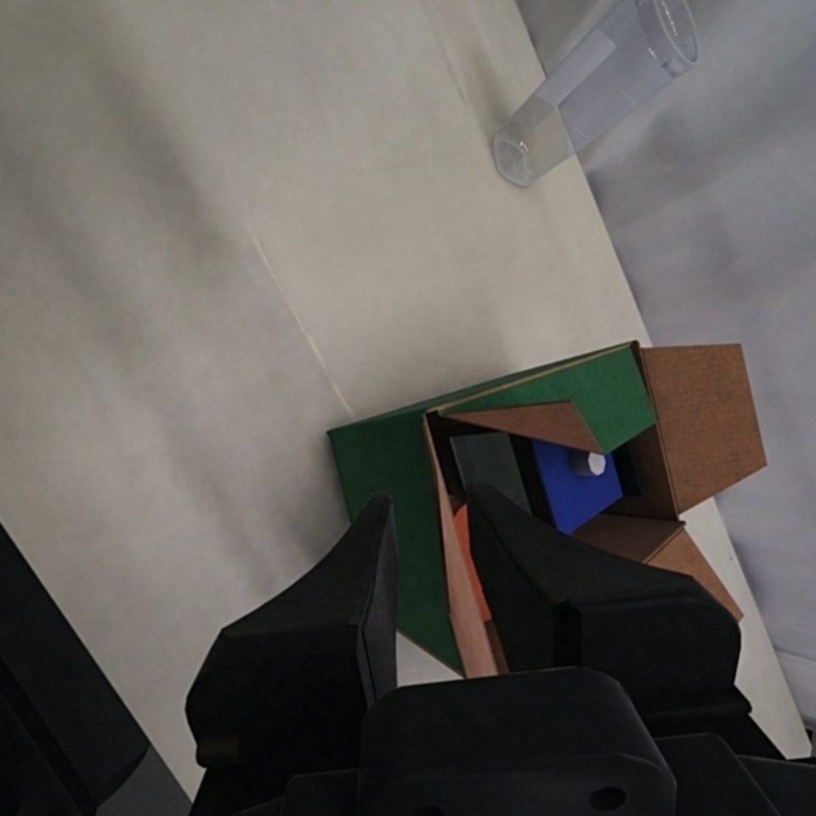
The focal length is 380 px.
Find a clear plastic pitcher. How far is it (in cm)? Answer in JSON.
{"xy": [623, 71], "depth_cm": 32.1}
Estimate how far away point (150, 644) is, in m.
0.217
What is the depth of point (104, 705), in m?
0.623
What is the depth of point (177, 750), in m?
0.217
